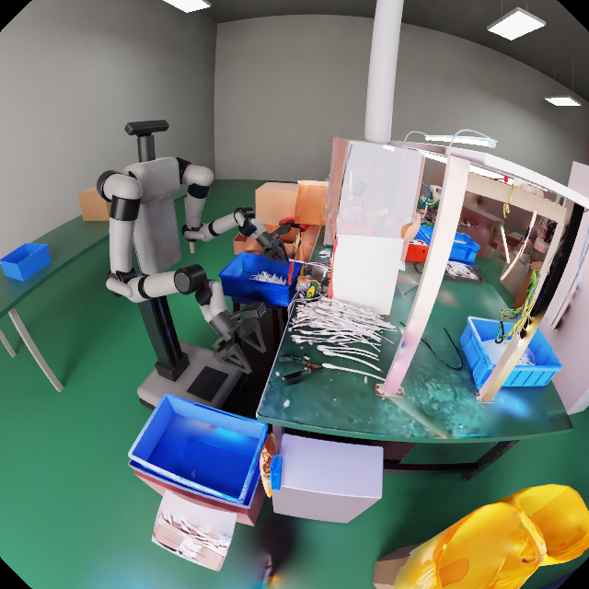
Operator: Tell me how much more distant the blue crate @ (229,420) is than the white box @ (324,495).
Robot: About 0.234 meters further away.
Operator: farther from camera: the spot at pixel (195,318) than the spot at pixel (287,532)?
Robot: yes
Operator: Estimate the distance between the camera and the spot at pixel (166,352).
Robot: Somewhere near 1.223 meters.
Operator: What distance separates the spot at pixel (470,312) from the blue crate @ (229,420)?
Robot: Somewhere around 1.074 meters.
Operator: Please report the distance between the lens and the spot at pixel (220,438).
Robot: It's roughly 0.908 meters from the lens.
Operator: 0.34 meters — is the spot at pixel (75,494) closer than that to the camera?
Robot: no
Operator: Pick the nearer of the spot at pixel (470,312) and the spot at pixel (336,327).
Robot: The spot at pixel (336,327) is in front.
